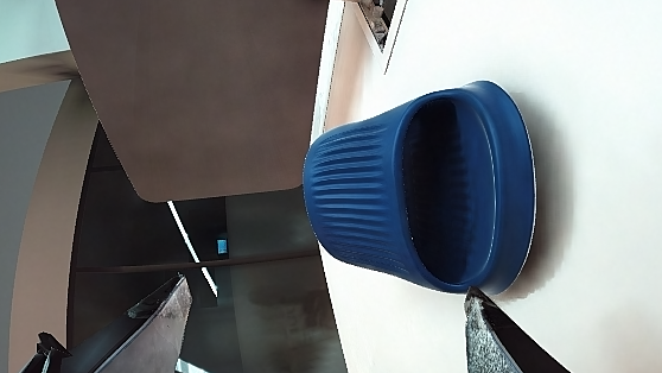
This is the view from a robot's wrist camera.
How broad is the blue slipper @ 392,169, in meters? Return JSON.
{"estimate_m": 0.096}

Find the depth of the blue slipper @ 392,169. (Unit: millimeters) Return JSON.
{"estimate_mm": 169}

